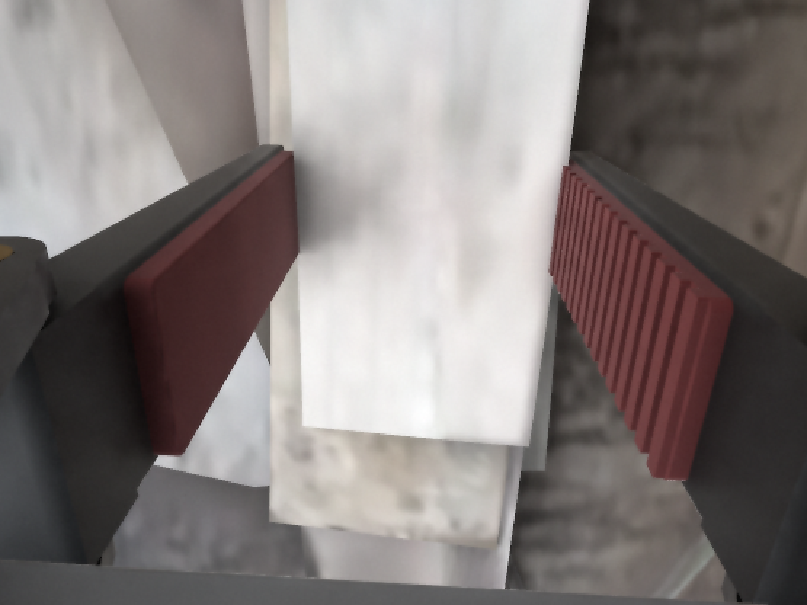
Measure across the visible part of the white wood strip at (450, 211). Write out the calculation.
Physical span ~ 5.2 cm
Edge pixels: (296, 211), (556, 211)
Span in pixels = 556 - 296 = 260 px
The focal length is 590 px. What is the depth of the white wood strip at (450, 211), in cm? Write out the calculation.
Distance from the camera = focal length * physical span / span in pixels = 590 * 5.2 / 260 = 11.8 cm
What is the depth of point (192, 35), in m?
0.12
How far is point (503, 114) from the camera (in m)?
0.11
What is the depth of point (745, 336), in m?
0.05
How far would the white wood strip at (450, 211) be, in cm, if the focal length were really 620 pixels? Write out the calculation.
Distance from the camera = focal length * physical span / span in pixels = 620 * 5.2 / 260 = 12.4 cm
